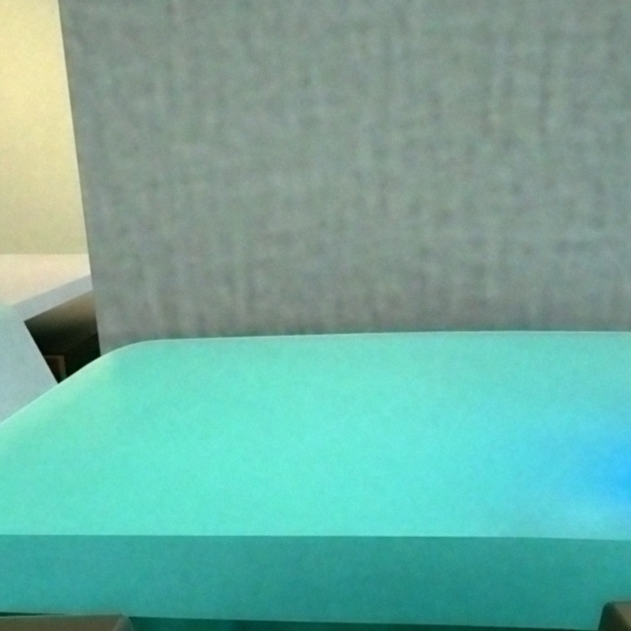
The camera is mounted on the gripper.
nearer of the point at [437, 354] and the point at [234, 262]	point at [437, 354]
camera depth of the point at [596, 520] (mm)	63
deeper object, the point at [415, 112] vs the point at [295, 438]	point at [415, 112]
